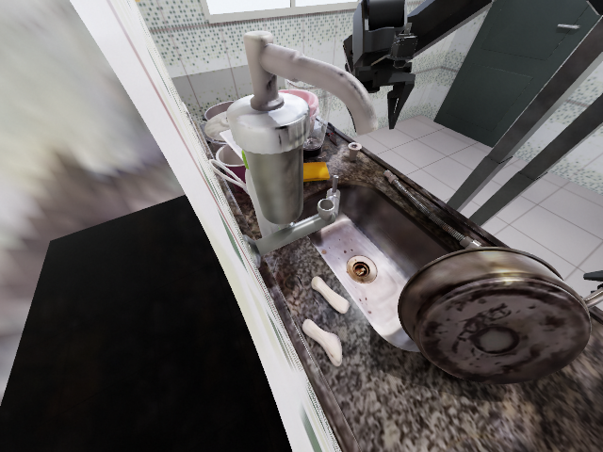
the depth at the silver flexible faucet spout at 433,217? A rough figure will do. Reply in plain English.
The depth is 48 centimeters.
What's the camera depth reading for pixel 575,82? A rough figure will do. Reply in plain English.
43 centimeters or so.
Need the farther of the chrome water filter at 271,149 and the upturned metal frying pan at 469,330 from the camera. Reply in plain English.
The upturned metal frying pan lies farther out.
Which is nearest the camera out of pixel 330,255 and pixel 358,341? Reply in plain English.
Pixel 358,341 is nearer the lens.
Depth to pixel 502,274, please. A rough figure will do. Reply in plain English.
Pixel 502,274 sits about 22 centimeters away.
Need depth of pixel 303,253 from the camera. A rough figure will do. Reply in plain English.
Somewhere near 45 centimeters.
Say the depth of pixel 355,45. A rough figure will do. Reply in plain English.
Maybe 35 centimeters.
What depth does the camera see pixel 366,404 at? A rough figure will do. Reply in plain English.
Depth: 29 centimeters.
